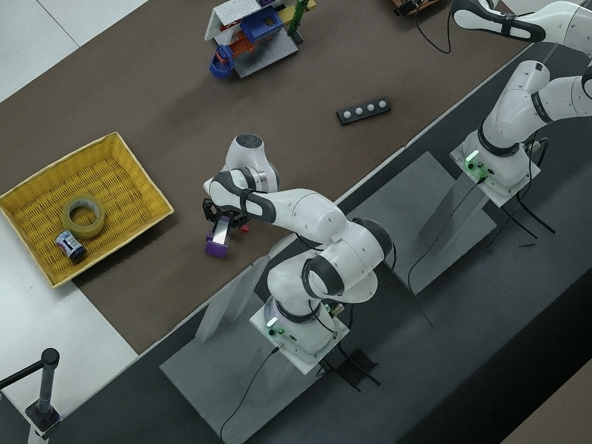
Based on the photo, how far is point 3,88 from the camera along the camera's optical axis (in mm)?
4324

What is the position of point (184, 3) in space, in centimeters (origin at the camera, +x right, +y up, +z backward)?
(-32.2, 63.4, -452.5)

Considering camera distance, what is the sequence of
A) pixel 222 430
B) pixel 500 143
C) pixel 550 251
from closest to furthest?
1. pixel 500 143
2. pixel 222 430
3. pixel 550 251

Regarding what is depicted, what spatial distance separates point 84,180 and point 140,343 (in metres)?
0.48

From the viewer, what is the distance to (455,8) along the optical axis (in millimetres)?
4107

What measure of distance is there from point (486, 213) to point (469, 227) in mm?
98

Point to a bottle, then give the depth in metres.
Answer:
(71, 243), 4.130 metres

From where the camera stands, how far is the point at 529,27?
4059 mm

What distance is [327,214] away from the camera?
3.70 metres

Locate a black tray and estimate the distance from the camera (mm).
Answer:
[355,115], 4495 mm

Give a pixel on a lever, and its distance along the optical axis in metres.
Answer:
[294, 33], 4.409 metres

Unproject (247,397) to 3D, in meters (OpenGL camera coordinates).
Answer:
(-0.151, -0.548, -4.881)

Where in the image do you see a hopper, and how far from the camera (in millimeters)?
(217, 247), 4192 millimeters

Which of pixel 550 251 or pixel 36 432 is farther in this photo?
pixel 550 251

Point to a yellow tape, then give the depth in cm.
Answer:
(70, 205), 416.6 cm

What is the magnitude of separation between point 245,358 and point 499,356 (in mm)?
848

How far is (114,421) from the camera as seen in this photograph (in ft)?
15.71

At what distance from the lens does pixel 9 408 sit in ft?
15.54

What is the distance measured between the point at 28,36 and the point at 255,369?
3.900ft

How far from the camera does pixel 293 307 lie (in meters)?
4.16

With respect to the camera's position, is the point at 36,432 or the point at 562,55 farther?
the point at 562,55

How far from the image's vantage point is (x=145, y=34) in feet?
14.65

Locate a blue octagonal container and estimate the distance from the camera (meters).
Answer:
[222,69], 4.424 meters
